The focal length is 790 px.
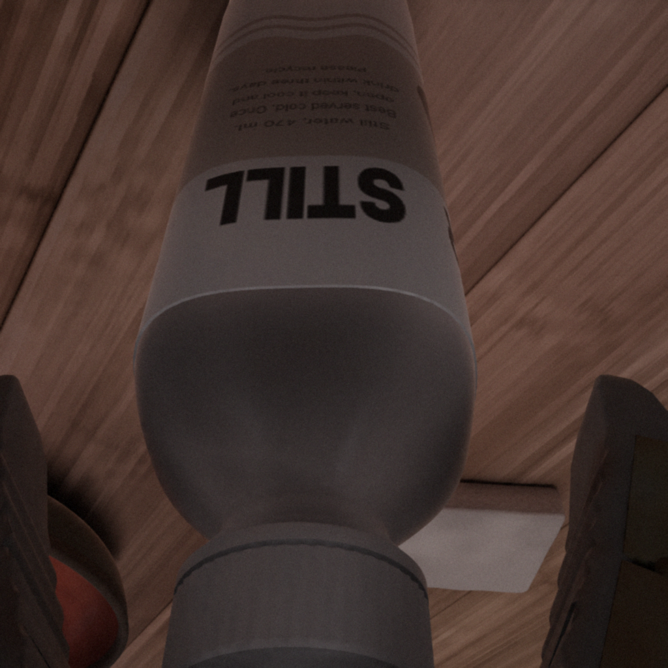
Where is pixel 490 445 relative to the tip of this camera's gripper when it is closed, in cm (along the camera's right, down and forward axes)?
(8.2, 4.5, 25.2)

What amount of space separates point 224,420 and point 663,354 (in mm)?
285

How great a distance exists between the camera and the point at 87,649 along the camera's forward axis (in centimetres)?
45.1

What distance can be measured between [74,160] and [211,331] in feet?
0.638

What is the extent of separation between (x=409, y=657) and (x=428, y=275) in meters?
0.055

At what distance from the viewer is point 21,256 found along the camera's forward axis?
31.0 centimetres

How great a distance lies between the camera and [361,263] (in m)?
0.119

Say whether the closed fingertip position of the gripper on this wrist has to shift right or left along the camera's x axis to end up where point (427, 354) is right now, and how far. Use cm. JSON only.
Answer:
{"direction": "right", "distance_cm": 1.8}

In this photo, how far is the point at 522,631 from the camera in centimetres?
52.0

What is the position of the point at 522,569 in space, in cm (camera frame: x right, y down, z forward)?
(10.3, 12.9, 43.0)

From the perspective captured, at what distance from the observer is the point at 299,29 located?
0.186 metres

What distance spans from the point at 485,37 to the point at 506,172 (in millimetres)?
51

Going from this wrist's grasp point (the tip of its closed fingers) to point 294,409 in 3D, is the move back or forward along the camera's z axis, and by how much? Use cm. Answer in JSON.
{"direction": "back", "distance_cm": 2.8}

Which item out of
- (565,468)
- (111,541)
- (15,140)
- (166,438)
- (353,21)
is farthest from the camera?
(111,541)

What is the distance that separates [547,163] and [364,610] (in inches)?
8.78

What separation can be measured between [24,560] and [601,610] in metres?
0.071

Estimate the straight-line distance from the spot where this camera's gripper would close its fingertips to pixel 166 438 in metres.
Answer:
0.029

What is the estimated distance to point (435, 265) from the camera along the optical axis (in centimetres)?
12.5

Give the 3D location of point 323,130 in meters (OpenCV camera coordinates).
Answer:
(-0.002, -0.039, 0.149)

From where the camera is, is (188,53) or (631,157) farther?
(631,157)

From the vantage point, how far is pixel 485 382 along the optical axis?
0.358m

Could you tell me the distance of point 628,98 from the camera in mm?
264

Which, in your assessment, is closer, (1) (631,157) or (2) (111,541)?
(1) (631,157)

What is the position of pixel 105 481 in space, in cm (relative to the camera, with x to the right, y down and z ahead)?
(-11.9, 7.7, 41.0)

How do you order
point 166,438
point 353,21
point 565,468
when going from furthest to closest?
point 565,468
point 353,21
point 166,438

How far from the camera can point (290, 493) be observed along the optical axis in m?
0.107

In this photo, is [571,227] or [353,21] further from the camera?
[571,227]
